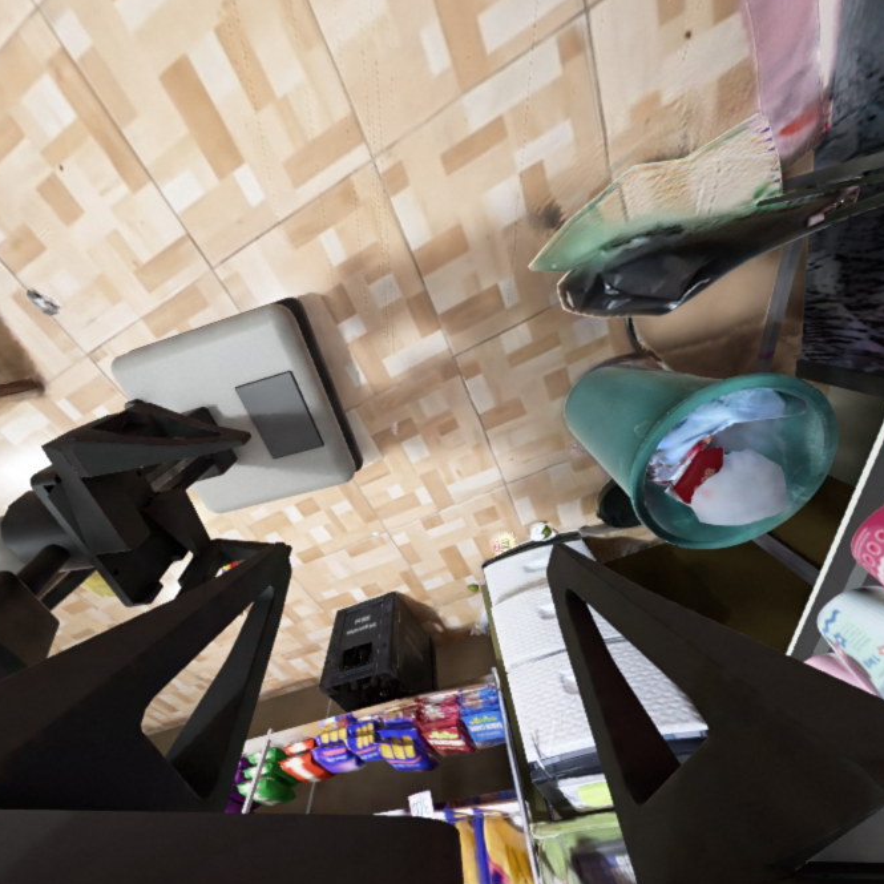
jaw tip to point 81,520 distance: 19.9 centimetres.
point 56,523 L/R of the fingertips: Left.
